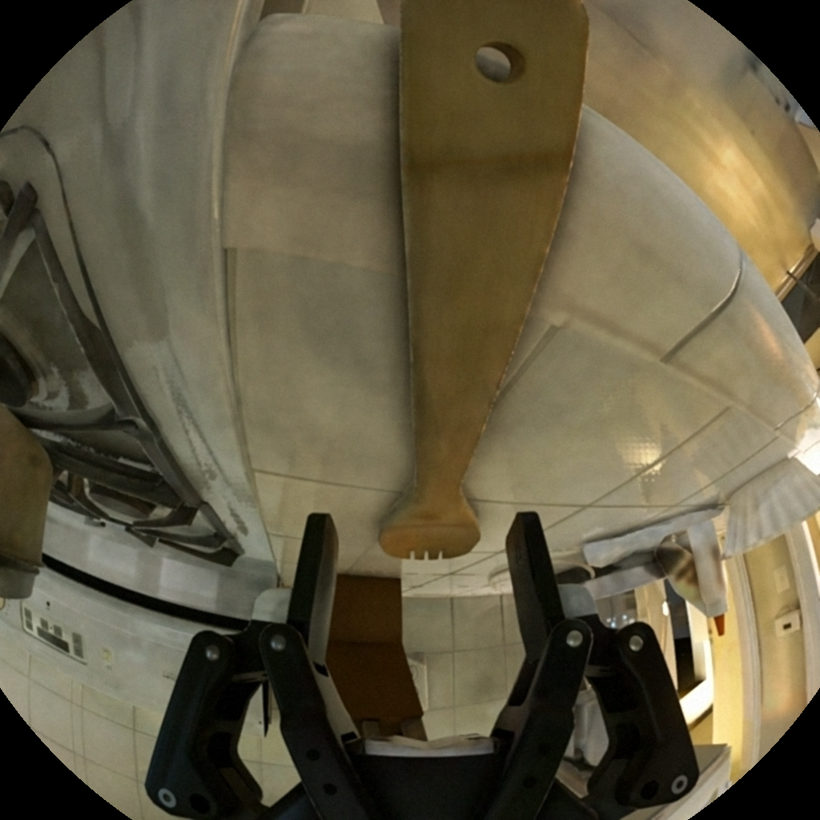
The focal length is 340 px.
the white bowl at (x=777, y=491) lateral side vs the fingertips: right
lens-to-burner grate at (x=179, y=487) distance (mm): 169
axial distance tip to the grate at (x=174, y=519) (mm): 43
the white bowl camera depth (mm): 161
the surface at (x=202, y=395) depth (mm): 97
